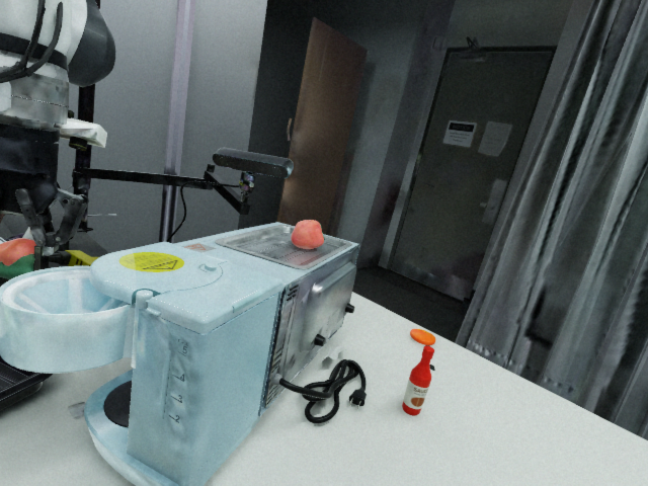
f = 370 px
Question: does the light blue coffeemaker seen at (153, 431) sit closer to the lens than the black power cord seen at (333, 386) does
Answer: Yes

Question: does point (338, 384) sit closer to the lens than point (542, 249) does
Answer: Yes

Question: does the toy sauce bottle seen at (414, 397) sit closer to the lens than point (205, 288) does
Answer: No

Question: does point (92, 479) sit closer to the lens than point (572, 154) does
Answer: Yes

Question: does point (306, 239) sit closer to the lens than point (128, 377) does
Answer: No

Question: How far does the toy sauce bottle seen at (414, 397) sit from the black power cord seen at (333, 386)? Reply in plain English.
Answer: Straight line: 12.3 centimetres.

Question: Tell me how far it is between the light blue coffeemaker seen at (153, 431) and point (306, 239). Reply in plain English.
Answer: Around 34.3 centimetres, point to point.

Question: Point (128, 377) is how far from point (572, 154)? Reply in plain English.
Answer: Around 185.3 centimetres, point to point.

